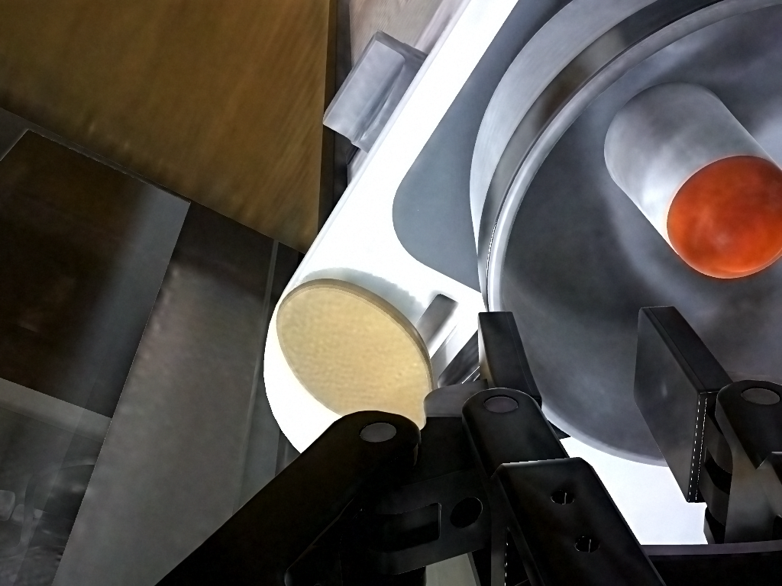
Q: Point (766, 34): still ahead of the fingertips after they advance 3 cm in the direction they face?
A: Yes.
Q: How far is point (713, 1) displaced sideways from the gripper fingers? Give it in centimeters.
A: Right by 2.4 cm.
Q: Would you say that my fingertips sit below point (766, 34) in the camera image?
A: Yes.
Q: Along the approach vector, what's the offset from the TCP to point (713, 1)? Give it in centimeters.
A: 1.3 cm.
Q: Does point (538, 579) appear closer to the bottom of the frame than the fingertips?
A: Yes.
